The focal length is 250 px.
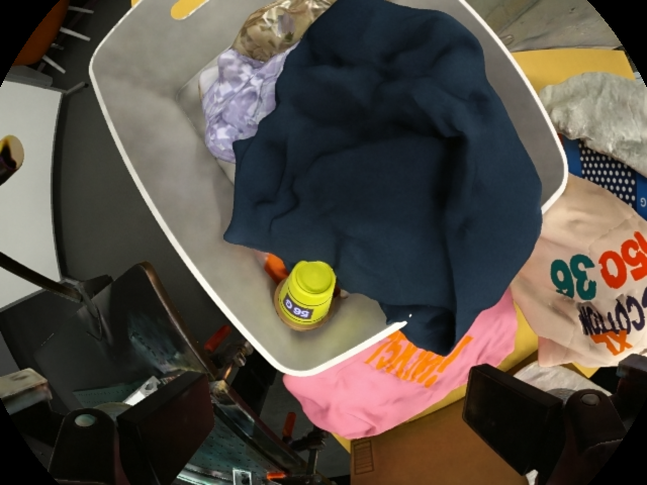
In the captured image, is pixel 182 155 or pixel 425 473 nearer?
pixel 182 155

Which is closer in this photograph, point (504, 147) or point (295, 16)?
point (504, 147)

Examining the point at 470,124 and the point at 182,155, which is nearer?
the point at 470,124

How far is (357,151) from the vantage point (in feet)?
0.435

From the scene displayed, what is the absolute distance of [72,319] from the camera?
0.951ft

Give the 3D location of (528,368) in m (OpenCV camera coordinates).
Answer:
(0.366, 0.225, 0.293)

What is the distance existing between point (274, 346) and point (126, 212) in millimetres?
1459

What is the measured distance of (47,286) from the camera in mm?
188

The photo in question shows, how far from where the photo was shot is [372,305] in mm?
195

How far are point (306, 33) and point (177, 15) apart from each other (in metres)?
0.360

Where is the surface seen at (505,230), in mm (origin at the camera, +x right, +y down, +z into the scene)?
(110, -7, 121)

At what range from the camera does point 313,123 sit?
14.6 cm

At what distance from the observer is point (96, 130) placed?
1008 millimetres

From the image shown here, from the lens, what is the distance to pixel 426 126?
0.110 m

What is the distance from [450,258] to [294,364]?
136 millimetres

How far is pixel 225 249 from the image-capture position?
0.204 metres

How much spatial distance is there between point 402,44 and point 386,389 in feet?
1.450

